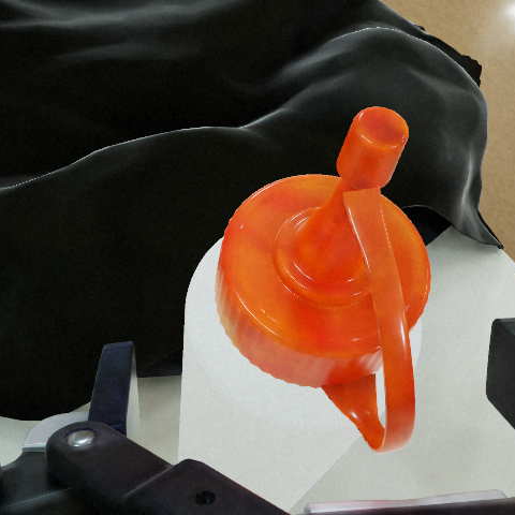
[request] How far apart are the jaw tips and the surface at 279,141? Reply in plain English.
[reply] I'd put it at 12.7 centimetres.
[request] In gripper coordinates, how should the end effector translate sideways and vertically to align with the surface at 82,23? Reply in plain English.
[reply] You'd move 7.4 centimetres left and 8.5 centimetres up.
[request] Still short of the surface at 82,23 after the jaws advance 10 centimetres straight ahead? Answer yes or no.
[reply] yes
